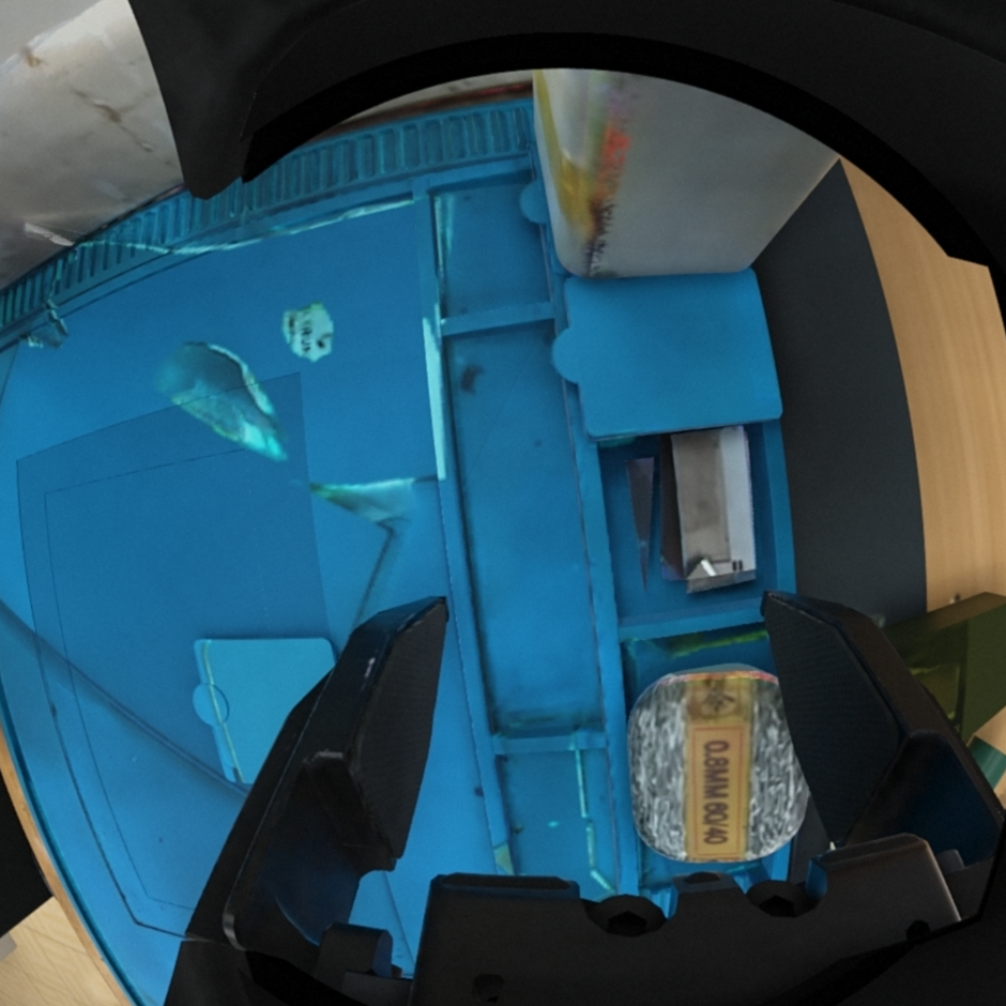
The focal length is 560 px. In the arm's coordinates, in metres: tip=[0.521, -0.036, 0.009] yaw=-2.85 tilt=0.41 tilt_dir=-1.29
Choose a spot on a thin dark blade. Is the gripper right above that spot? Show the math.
Thin dark blade: at (643, 490)
Spot straight below the gripper: (601, 589)
Gap right in the picture ≈ 0.011 m
Gap up in the picture ≈ 0.023 m
Picture right, in the arm's axes = (cos(yaw), sin(yaw)) = (cos(-2.85), sin(-2.85)) = (-0.958, -0.287)
Picture up, in the arm's axes = (-sin(yaw), cos(yaw)) = (0.287, -0.958)
Move = gap right * picture right + gap up * picture up = 0.011 * (-0.958, -0.287) + 0.023 * (0.287, -0.958) = (-0.004, -0.025) m
New position = tip + move = (0.521, -0.036) + (-0.004, -0.025) = (0.517, -0.061) m
Distance to move = sqrt((-0.004)^2 + (-0.025)^2) = 0.025 m
Lined up (within 0.02 m)? 0.025 >= 0.02, so no
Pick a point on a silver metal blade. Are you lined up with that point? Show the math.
Silver metal blade: at (717, 474)
Spot straight below the gripper: (601, 589)
Gap right in the picture ≈ 0.030 m
Gap up in the picture ≈ 0.027 m
Picture right, in the arm's axes = (cos(yaw), sin(yaw)) = (cos(-2.85), sin(-2.85)) = (-0.958, -0.287)
Picture up, in the arm's axes = (-sin(yaw), cos(yaw)) = (0.287, -0.958)
Move = gap right * picture right + gap up * picture up = 0.030 * (-0.958, -0.287) + 0.027 * (0.287, -0.958) = (-0.021, -0.034) m
New position = tip + move = (0.521, -0.036) + (-0.021, -0.034) = (0.500, -0.070) m
Distance to move = sqrt((-0.021)^2 + (-0.034)^2) = 0.040 m
Lined up (within 0.02 m)? 0.040 >= 0.02, so no
